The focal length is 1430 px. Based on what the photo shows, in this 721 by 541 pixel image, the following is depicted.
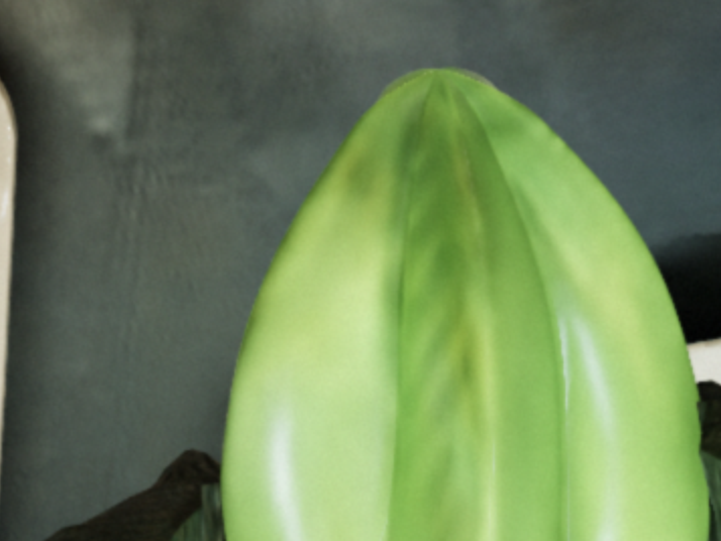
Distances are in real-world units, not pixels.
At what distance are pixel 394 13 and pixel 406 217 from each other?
92mm

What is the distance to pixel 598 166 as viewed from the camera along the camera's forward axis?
228 mm

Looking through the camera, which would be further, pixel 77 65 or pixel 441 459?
pixel 77 65

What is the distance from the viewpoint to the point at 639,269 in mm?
131

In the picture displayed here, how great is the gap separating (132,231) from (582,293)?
0.382 ft

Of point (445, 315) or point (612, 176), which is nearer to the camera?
point (445, 315)

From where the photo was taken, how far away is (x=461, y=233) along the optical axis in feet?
0.40

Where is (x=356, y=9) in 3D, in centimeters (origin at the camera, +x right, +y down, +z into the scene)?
(-0.1, -3.9, 21.3)

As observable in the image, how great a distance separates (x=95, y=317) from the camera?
0.24 metres

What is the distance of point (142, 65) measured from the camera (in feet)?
0.71

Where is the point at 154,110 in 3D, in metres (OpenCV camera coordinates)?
(-0.031, -0.025, 0.220)

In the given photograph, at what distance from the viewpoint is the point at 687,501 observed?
137 millimetres

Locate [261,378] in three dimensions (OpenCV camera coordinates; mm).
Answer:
(-9, 10, 132)

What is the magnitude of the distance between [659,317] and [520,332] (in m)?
0.02

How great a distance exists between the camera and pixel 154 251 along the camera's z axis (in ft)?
0.77

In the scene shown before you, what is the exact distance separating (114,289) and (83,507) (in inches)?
1.84

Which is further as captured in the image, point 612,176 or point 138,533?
point 612,176

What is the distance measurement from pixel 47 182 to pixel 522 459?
0.407 feet

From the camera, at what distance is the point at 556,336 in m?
0.13

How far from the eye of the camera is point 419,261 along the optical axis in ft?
0.41

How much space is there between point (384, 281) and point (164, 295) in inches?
4.50
